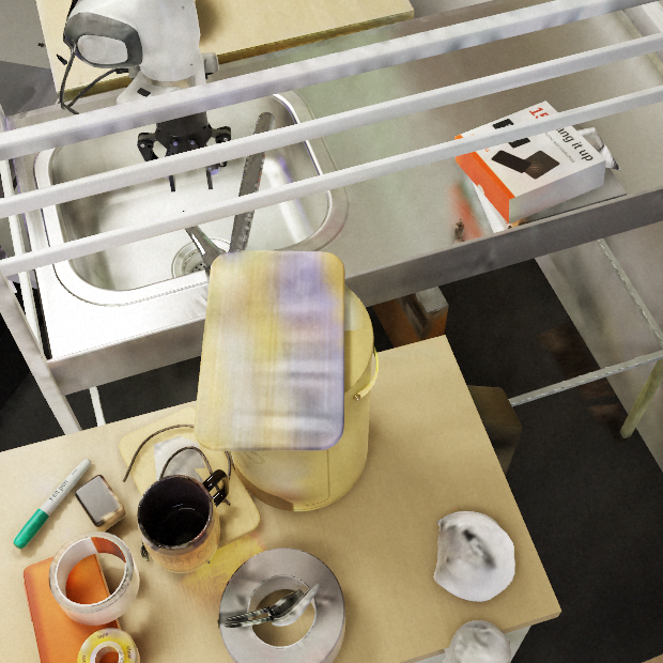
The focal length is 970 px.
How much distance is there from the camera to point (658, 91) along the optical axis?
1.215 meters

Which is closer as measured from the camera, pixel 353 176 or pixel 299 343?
pixel 299 343

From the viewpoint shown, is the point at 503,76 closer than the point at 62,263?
Yes

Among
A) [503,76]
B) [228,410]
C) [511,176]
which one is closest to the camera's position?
[228,410]

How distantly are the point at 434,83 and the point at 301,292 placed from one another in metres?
0.720

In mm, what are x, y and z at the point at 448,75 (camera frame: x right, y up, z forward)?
(202, 440, 1648)

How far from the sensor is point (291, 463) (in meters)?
1.113

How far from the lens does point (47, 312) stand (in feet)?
4.609

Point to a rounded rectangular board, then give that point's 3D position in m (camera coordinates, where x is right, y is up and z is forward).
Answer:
[295, 313], at (-0.039, 0.019, 1.049)

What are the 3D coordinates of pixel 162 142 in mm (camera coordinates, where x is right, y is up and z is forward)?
(-251, 279, 1426)

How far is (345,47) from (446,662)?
3.390 ft

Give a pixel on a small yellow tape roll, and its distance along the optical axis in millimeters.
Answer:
[104, 646], 1109 millimeters

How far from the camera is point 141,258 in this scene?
5.371 feet

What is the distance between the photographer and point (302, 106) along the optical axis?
1.609 meters

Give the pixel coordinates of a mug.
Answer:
(187,540)

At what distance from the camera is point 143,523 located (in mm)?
1162

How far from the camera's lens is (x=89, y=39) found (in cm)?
126.1

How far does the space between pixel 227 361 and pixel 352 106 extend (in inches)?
28.88

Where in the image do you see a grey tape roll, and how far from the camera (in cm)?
(259, 567), 115.7 cm

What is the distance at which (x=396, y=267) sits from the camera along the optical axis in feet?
4.498

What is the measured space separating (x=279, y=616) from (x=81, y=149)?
2.881 feet
